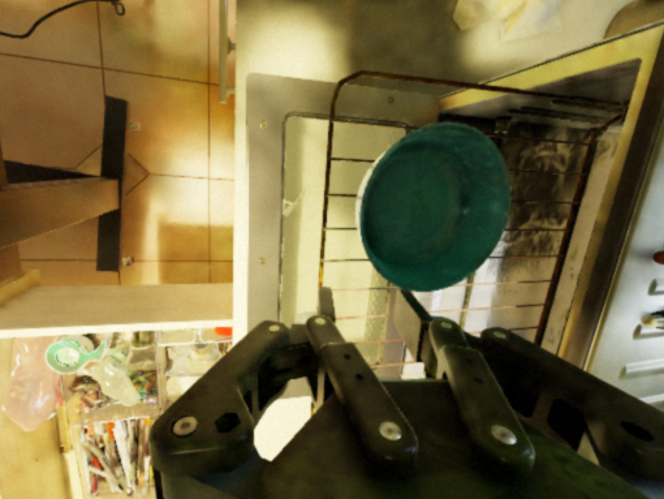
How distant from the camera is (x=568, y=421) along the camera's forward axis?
4.19 inches

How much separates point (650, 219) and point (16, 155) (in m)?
1.545

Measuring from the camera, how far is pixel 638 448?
7.6 centimetres

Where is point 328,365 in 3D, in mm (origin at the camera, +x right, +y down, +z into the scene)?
(-2, 35, 89)

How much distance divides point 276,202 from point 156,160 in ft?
3.493

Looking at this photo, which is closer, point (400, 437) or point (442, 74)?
point (400, 437)

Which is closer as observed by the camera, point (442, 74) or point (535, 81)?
point (535, 81)

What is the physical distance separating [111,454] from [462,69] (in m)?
0.892

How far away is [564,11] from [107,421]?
0.971 meters

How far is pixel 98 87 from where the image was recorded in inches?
37.61

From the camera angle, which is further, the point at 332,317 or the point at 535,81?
the point at 535,81

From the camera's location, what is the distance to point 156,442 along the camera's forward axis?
0.063m

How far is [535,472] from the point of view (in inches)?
2.71

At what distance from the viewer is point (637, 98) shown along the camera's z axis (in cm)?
16.1

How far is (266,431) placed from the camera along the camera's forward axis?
0.440m

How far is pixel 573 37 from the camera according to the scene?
1.357 ft

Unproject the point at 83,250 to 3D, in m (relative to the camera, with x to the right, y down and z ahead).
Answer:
(-1.001, 0.003, 1.079)
